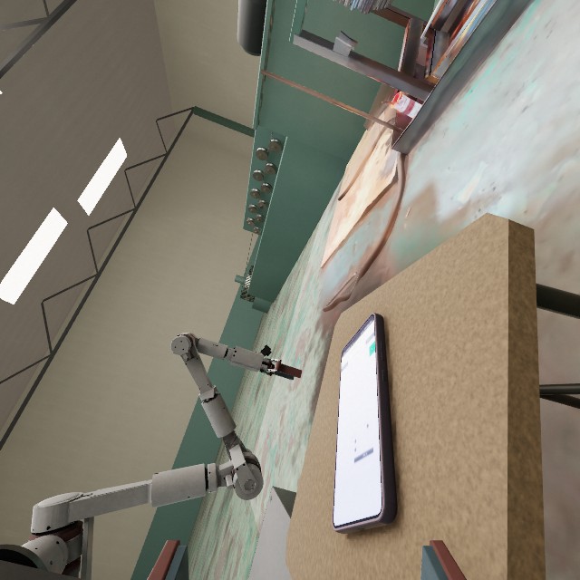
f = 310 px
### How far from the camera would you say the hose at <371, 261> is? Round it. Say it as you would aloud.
One hundred fifty-six centimetres.

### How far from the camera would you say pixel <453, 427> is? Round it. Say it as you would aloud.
Sixteen centimetres.

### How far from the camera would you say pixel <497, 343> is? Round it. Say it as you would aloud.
Fifteen centimetres.

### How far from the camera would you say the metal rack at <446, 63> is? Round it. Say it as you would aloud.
One hundred thirty-six centimetres.

